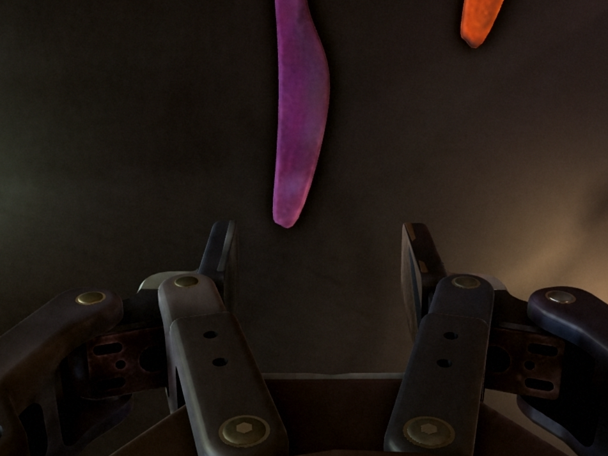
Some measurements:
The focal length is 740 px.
Depth reading at the purple knife @ (291,185), in metres? Just the number.
0.292
What's the depth to the orange knife @ (475,4), in metres? Just the number.
0.287
depth from camera for the spot at pixel (339,28)
Give it in metres. Just the number.
0.291
Between the spot at pixel (472,368) and the spot at pixel (151,386), which is nearer the lens?
spot at pixel (472,368)
So how far away from us is the spot at pixel (495,138) in this picture, in metres? Just the number.
0.298
Less than 0.2 metres between the lens and the spot at pixel (413,429)?
Yes
